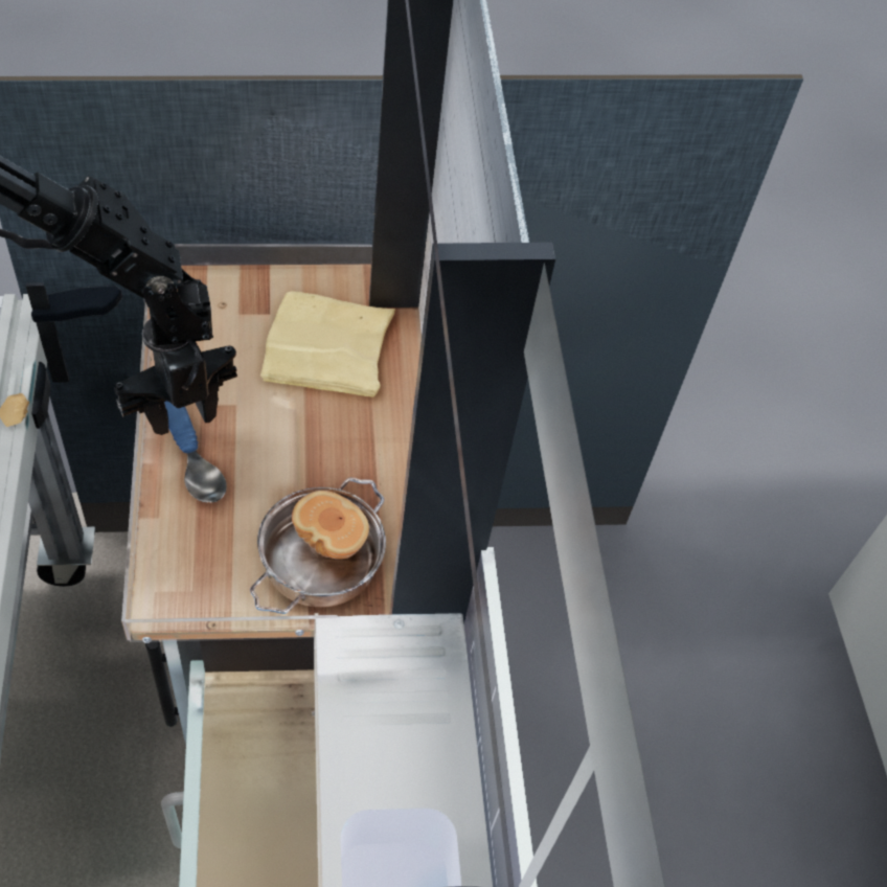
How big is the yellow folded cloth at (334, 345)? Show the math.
Physical size ≈ 10.2 cm
Opposite edges: (268, 333), (379, 354)
Apparent size = √((379 − 268)² + (354 − 333)²) = 113 px
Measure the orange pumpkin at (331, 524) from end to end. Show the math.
Physical size ≈ 6.2 cm
Opposite edges: (303, 496), (357, 550)
Apparent size = √((357 − 303)² + (550 − 496)²) = 76 px
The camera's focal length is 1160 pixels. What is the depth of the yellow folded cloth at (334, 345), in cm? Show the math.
Distance from the camera = focal length × physical size ÷ apparent size = 1160 × 10.2 ÷ 113 = 104.7 cm
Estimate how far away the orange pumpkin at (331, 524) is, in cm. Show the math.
Distance from the camera = focal length × physical size ÷ apparent size = 1160 × 6.2 ÷ 76 = 94.6 cm
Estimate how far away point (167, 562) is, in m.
0.916
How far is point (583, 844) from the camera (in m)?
1.304
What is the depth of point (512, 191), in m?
0.604
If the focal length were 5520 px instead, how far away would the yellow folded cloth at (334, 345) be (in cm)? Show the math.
Distance from the camera = focal length × physical size ÷ apparent size = 5520 × 10.2 ÷ 113 = 498.3 cm
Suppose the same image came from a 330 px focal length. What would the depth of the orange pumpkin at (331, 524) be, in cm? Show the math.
Distance from the camera = focal length × physical size ÷ apparent size = 330 × 6.2 ÷ 76 = 26.9 cm
